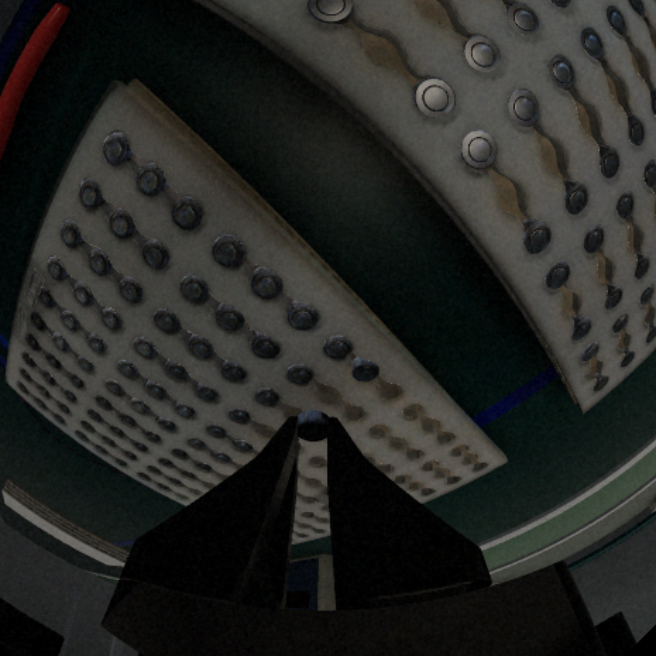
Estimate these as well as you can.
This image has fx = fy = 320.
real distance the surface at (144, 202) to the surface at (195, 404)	4.1 inches
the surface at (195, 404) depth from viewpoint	6.1 inches
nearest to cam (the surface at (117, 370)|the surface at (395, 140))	The surface at (395, 140)
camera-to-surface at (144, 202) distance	3.8 inches
